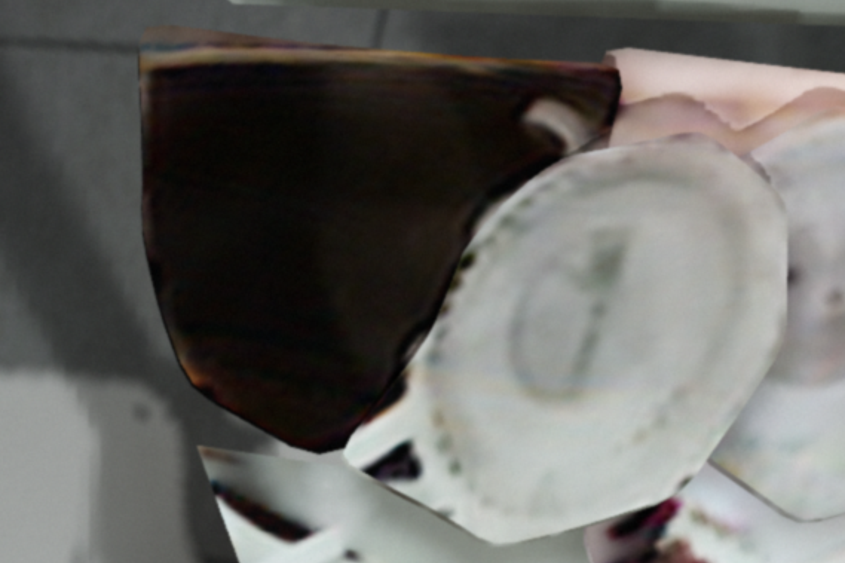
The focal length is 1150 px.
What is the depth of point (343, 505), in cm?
25.3
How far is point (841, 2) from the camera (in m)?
0.28
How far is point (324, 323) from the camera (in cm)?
21.8
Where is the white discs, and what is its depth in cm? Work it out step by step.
Location: (628, 352)
Endpoints: (476, 540), (718, 142)
Apparent size = √((718 - 476)² + (540 - 142)²) = 466 px
Real size ≈ 8.1 cm
Depth = focal length · real size / apparent size = 1150 · 8.1 / 466 = 20.0 cm
